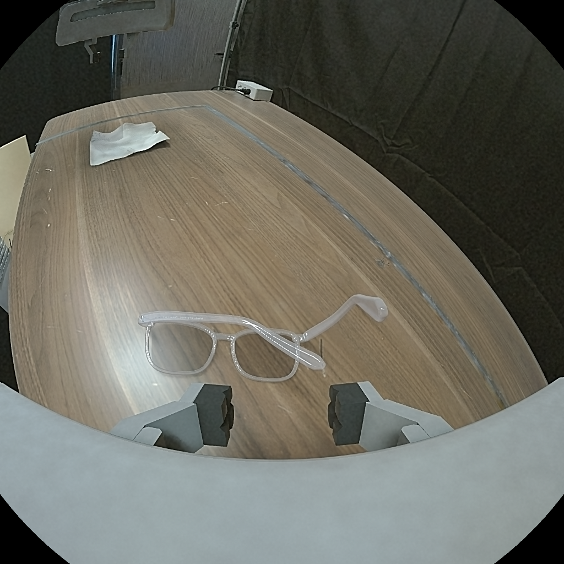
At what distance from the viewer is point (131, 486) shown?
22mm

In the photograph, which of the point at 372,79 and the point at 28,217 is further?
the point at 372,79

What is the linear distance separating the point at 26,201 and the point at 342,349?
1.594 ft

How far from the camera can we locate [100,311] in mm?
178

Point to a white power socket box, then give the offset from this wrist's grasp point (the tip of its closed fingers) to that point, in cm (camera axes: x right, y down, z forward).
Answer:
(260, 95), offset (-7.3, -67.5, 56.3)

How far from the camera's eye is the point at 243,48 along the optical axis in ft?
2.04

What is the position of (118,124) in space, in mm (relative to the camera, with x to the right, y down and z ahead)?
(-371, -356, 380)

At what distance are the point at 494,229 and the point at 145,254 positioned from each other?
2.100ft

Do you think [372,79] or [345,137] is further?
[345,137]

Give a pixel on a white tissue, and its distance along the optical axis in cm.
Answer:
(107,142), 32.4 cm

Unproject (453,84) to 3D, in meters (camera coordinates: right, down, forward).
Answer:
(0.366, -0.421, 0.301)

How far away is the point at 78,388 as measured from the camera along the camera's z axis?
0.444 feet

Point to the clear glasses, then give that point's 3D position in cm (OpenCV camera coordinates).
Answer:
(176, 354), at (-8.5, 5.8, 17.7)

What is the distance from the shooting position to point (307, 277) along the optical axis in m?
0.27

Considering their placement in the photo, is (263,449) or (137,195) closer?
(263,449)

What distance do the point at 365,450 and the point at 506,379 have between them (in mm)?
333

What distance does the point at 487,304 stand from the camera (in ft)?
1.20

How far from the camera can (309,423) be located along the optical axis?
179mm

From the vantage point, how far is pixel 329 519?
21 millimetres

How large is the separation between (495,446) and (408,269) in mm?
351
